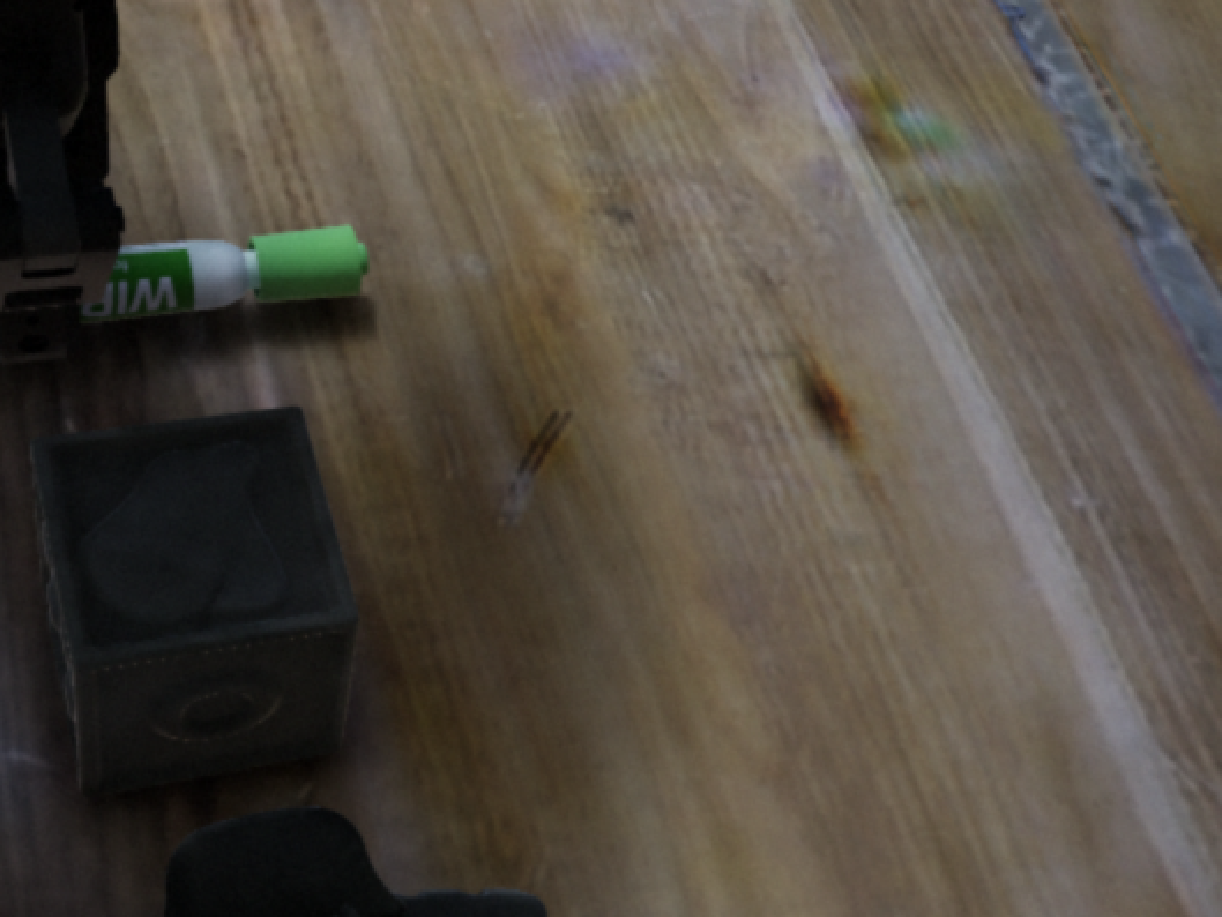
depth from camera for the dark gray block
roughly 40 centimeters

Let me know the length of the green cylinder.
roughly 3 centimeters

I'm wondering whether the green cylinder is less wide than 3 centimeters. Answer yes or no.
yes

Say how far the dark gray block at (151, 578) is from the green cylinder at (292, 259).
roughly 12 centimeters

